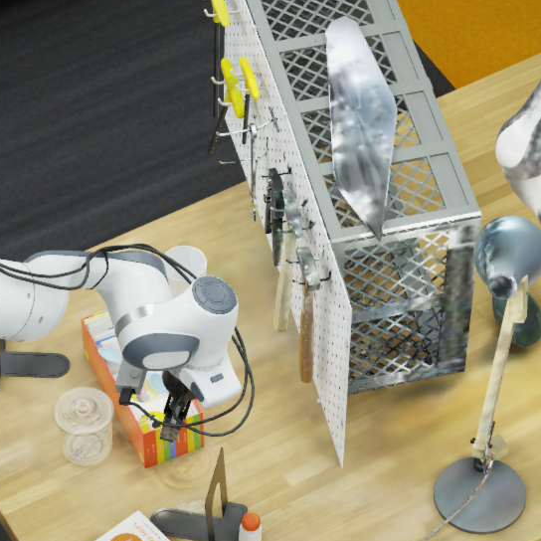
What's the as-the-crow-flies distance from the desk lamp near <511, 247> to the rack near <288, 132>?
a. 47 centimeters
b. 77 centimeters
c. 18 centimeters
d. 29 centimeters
a
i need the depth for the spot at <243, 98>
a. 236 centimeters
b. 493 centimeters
b
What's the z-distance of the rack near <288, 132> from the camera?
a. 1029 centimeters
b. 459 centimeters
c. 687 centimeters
b
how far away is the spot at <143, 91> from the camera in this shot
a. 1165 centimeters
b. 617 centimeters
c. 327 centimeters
b
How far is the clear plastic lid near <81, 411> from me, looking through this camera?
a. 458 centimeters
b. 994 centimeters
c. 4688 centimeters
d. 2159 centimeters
a
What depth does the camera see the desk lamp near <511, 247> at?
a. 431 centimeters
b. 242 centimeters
a
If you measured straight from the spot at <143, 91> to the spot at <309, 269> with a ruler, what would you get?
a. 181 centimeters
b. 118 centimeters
a
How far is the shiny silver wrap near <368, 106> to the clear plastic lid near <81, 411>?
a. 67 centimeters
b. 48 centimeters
a
